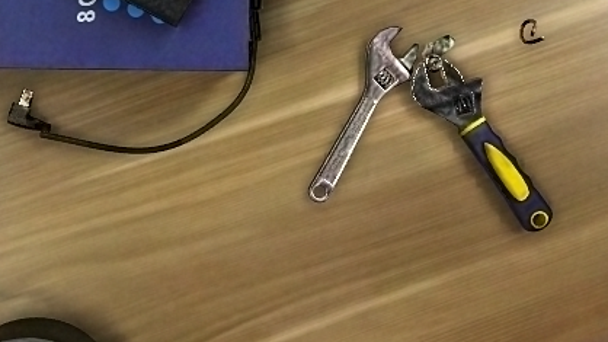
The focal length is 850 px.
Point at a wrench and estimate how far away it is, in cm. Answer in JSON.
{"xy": [512, 191], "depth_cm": 67.5}
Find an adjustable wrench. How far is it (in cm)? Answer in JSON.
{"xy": [346, 144], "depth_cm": 66.8}
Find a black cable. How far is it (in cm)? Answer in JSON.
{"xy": [15, 117], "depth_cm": 63.2}
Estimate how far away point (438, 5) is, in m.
0.674
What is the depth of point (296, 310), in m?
0.680
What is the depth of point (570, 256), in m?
0.706
